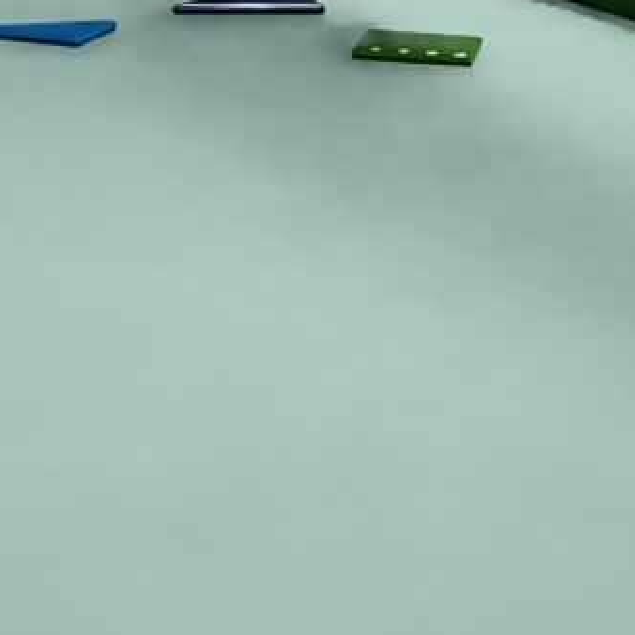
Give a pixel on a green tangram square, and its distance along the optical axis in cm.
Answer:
[405,49], 83.0 cm

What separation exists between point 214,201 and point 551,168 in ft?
0.275

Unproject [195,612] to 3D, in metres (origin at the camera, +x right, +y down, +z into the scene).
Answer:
(-0.016, 0.039, 0.446)

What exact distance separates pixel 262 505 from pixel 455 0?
449 millimetres

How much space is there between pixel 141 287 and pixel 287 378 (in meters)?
0.061

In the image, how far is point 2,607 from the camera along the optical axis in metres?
0.445

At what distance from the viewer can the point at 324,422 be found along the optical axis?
533 mm

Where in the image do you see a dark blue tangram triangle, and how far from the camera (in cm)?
(247, 2), 88.3 cm

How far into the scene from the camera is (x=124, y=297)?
0.602 m

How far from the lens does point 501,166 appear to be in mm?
722

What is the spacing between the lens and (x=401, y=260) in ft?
2.092

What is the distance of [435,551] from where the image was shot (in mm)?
475

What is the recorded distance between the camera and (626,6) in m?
0.904

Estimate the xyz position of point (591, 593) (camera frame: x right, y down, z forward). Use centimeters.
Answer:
(3.7, 3.8, 46.1)

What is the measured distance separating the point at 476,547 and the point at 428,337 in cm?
11.2

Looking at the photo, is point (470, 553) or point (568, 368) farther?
point (568, 368)

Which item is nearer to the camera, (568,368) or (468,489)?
(468,489)

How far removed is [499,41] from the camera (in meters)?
0.867

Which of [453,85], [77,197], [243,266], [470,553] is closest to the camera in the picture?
[470,553]

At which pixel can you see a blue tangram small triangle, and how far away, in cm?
(76, 31), 83.1 cm
